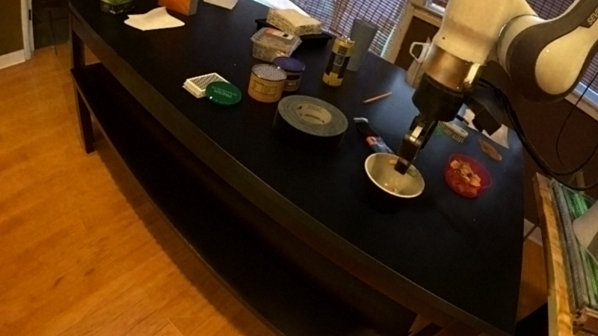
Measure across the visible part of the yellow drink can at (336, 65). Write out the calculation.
Actual size ~ 15.1 cm
Edges: (330, 86), (346, 37)
Size in pixels = sqrt((346 - 330)**2 + (86 - 37)**2) = 52 px
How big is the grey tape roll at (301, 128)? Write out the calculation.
Actual size ~ 14.6 cm
Edges: (275, 113), (343, 136)
Size in pixels = sqrt((343 - 275)**2 + (136 - 113)**2) = 72 px
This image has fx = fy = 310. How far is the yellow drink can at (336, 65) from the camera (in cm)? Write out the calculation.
Distance = focal length * actual size / size in pixels = 310 * 15.1 / 52 = 90.0 cm
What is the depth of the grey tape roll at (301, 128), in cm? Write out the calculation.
Distance = focal length * actual size / size in pixels = 310 * 14.6 / 72 = 62.9 cm
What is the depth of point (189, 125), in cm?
58.7
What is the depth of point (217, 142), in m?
0.56
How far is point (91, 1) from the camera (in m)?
0.97
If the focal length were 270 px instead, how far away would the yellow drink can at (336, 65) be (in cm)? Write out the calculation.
Distance = focal length * actual size / size in pixels = 270 * 15.1 / 52 = 78.4 cm
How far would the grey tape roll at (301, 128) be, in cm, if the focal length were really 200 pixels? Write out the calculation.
Distance = focal length * actual size / size in pixels = 200 * 14.6 / 72 = 40.6 cm
